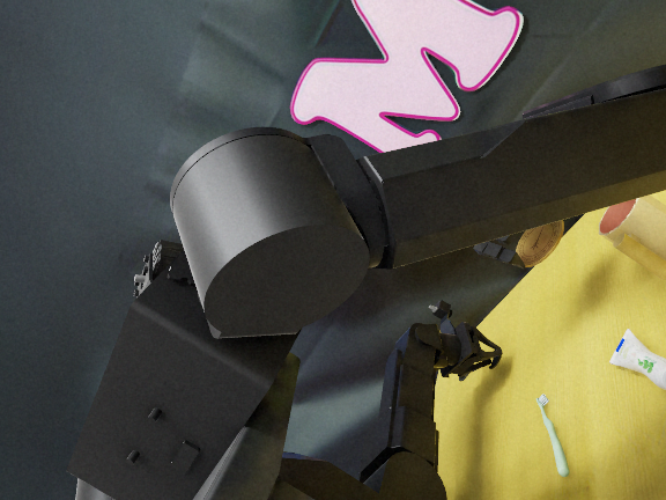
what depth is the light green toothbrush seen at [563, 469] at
~79.0 centimetres

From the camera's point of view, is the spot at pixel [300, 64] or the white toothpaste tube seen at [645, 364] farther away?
the spot at pixel [300, 64]

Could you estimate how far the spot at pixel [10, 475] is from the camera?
~131.5 centimetres

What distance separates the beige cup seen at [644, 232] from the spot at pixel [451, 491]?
~57.6 centimetres

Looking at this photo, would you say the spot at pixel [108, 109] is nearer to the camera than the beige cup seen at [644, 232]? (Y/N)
N

